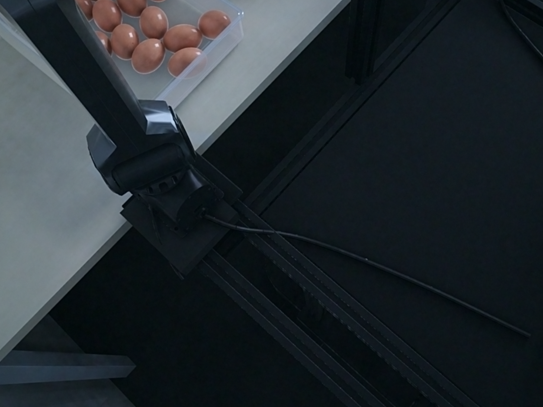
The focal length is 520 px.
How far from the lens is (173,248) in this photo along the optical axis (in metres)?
0.657

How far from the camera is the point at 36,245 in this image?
72.3 centimetres

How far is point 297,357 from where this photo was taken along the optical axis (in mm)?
633

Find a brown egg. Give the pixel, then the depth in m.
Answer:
(178, 33), 0.752 m

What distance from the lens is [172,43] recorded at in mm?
756

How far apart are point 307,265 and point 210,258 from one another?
0.422ft

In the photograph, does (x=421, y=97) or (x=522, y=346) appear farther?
(x=421, y=97)

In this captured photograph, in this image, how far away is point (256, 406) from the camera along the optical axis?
134.1cm

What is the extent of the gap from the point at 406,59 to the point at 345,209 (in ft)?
0.822

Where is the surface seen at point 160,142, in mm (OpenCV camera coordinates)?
(-112, -61, 522)

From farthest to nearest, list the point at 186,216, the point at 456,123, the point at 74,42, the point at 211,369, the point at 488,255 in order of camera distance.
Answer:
1. the point at 211,369
2. the point at 456,123
3. the point at 488,255
4. the point at 186,216
5. the point at 74,42

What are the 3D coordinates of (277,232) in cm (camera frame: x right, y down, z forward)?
(0.7, 3.8, 68.5)

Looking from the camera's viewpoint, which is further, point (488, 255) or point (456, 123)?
point (456, 123)

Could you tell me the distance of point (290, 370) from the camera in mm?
1359

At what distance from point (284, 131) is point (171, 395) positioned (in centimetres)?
81.1

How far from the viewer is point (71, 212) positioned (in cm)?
73.4

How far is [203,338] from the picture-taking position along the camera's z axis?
1404 millimetres

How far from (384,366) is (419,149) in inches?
22.52
